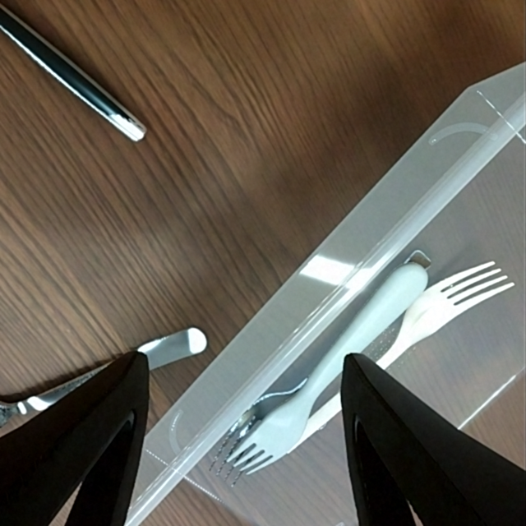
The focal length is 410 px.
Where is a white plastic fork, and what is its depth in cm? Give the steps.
Location: (275, 431)
Edge pixels: (247, 467), (423, 267)
Span in the image = √((423 - 247)² + (467 - 267)²) = 266 px
Physical span ≈ 15.2 cm
Depth = focal length × physical span / span in the image = 410 × 15.2 / 266 = 23.4 cm
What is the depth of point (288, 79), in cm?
21.1
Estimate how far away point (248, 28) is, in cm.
20.3
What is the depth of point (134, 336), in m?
0.24
